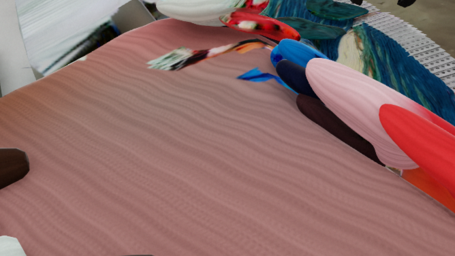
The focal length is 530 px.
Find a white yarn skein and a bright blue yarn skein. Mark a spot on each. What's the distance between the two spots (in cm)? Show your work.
White yarn skein: at (181, 4), depth: about 82.5 cm
Bright blue yarn skein: at (287, 50), depth: about 70.9 cm
Gap in the image plane: about 18.4 cm
Depth gap = 82.5 - 70.9 = 11.6 cm
Distance = sqrt(gap in the image plane^2 + depth gap^2) = sqrt(18.4^2 + 11.6^2) = 21.8 cm
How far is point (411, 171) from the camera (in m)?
0.667
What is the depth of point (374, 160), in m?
0.678
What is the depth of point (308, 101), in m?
0.666
